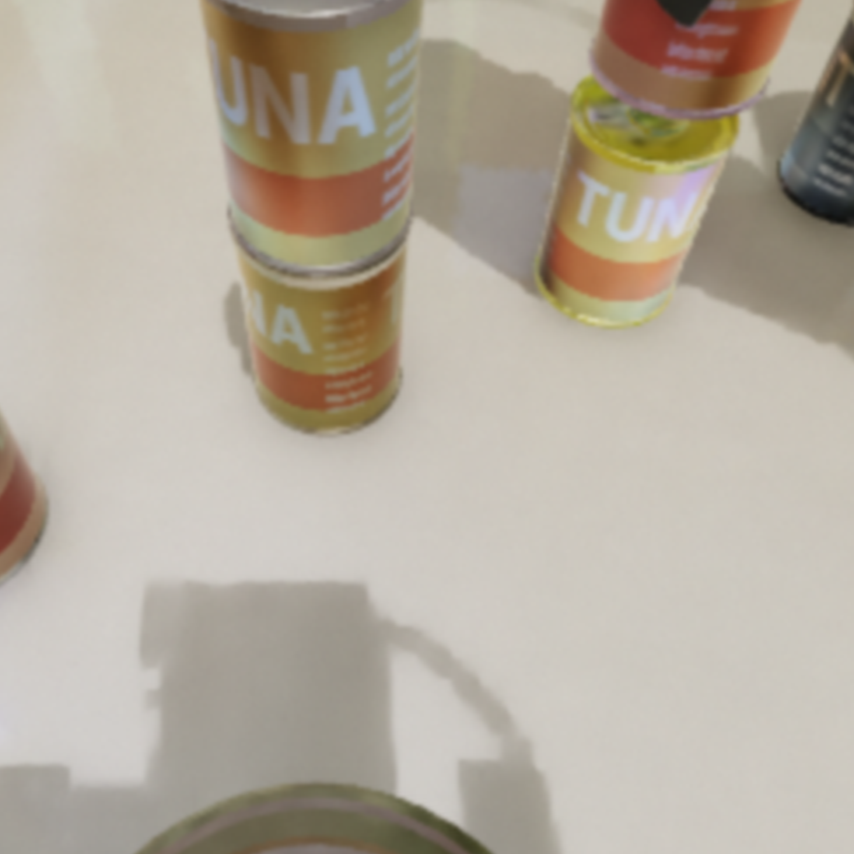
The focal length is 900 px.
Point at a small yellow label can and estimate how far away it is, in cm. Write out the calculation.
Position in the image: (659, 183)
Endpoints: (553, 189), (695, 230)
Apparent size = √((695 - 553)² + (230 - 189)²) = 148 px
Physical size ≈ 4.9 cm
Distance = focal length · physical size / apparent size = 900 · 4.9 / 148 = 29.8 cm
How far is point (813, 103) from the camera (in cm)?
35.9
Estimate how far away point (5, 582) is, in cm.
27.7
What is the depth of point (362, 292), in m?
0.26
